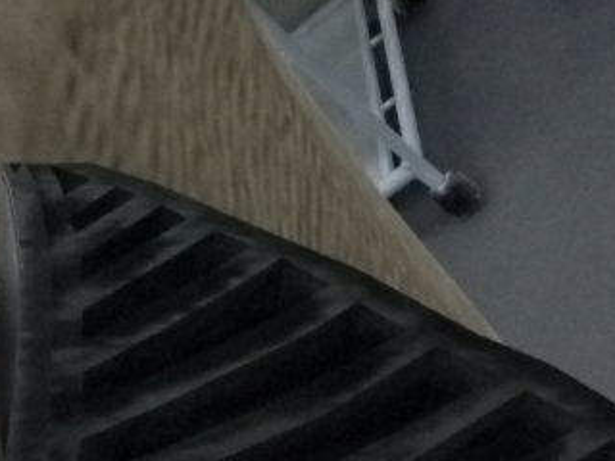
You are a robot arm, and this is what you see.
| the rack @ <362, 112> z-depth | 1869 mm |
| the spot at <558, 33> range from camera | 2000 mm |
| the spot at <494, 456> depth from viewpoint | 55 mm |
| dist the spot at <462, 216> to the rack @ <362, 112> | 178 mm |
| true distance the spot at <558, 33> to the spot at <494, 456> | 1977 mm |
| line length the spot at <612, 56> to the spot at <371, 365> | 1892 mm |
